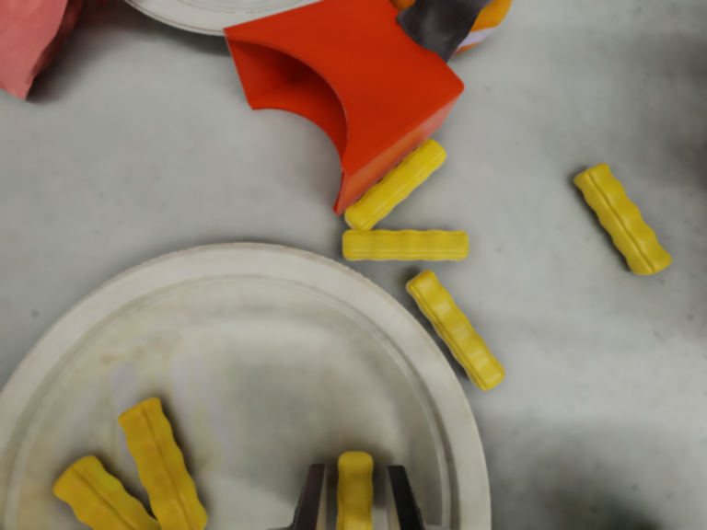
Distance from the yellow toy fry seen at (358,498) to pixel (63,187) (centimetres)? A rough figure will do. Don't use digits.
=> Eighteen centimetres
Does the yellow toy fry seen at (358,498) fall at a range of less than 20 centimetres from the camera? Return a boolean.
=> True
What distance separates pixel (402,283) from the camera (centimetres)? A rough figure will do. Don't use digits.
=> Twelve centimetres
Pick the farther one: pixel (119,61) or pixel (443,397).
=> Pixel (119,61)
Distance between pixel (538,171) and pixel (402,283) please
[centimetres] A rough figure will do. Don't use digits.
=> Nine centimetres
Tell me the distance from the viewpoint to pixel (530,327). [centimetres] A rough figure will do. Don't use digits.
=> Twelve centimetres
